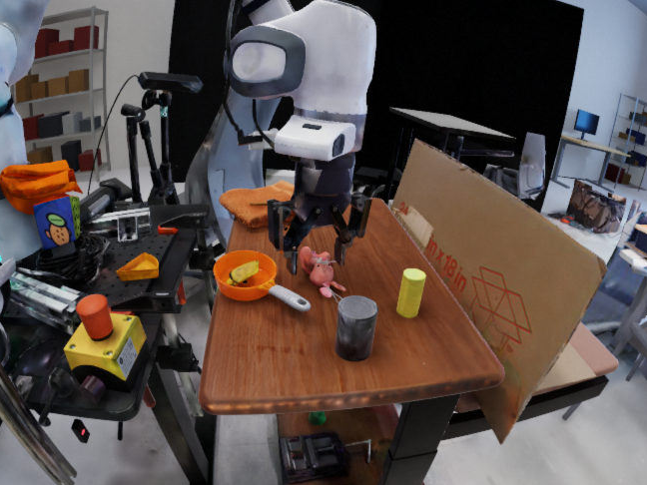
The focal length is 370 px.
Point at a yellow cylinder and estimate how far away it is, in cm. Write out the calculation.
Position in the image: (413, 291)
Edge pixels: (406, 317), (415, 268)
Apparent span = √((415 - 406)² + (317 - 268)²) = 50 px
True span ≈ 6.6 cm
Depth = focal length · true span / apparent span = 370 · 6.6 / 50 = 48.8 cm
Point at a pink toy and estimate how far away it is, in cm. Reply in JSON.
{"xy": [310, 259], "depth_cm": 52.9}
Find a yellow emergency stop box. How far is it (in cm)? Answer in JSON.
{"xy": [114, 338], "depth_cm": 32.0}
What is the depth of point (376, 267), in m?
0.593
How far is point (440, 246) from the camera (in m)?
0.665
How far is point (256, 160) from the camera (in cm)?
128.6
